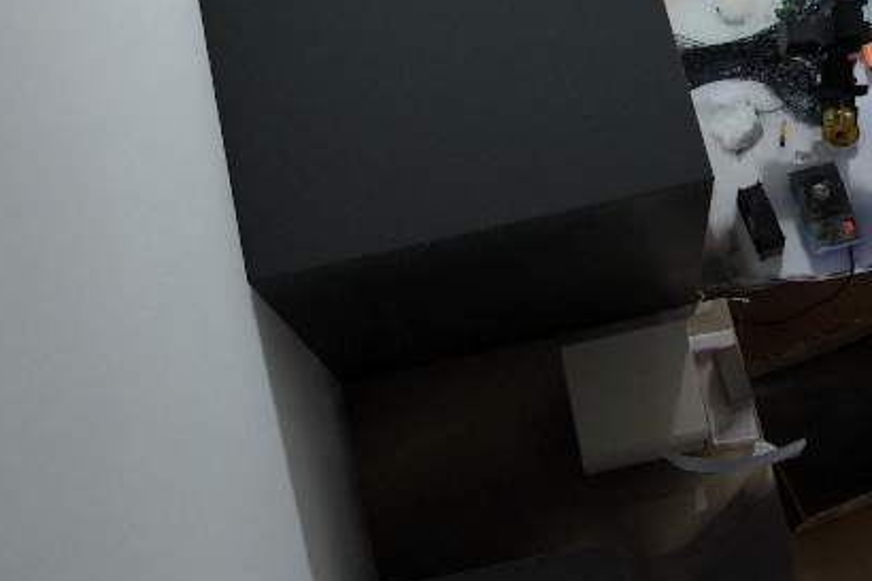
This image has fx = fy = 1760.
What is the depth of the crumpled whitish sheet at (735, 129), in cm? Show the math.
Actual size ≈ 10.1 cm
Endpoints: (719, 146), (756, 108)
Size in the image = √((756 − 719)² + (146 − 108)²) = 53 px
Depth = focal length × actual size ÷ size in the image = 1760 × 10.1 ÷ 53 = 335.4 cm
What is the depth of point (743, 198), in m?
3.16
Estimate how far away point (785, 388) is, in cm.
348.3
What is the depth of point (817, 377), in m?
3.48
